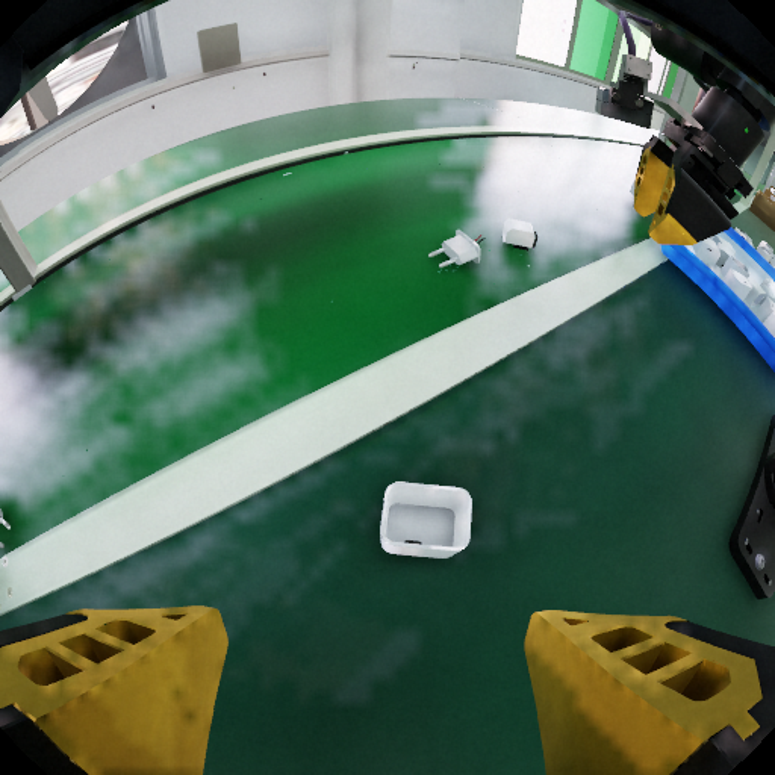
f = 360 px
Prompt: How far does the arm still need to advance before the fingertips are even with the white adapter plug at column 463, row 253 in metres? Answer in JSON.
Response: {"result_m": 0.243}

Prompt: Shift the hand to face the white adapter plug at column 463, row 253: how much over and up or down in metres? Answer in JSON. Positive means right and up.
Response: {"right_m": 0.071, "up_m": 0.150}

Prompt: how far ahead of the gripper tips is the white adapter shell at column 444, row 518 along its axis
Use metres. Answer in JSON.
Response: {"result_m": 0.100}

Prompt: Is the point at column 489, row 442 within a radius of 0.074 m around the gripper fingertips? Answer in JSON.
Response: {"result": false}

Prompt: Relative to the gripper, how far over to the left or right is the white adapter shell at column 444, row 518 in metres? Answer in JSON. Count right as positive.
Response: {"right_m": 0.033}

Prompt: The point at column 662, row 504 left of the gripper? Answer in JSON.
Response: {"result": false}

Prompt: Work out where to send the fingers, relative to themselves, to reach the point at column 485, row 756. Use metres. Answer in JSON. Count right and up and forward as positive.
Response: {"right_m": 0.051, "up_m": -0.123, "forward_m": 0.015}

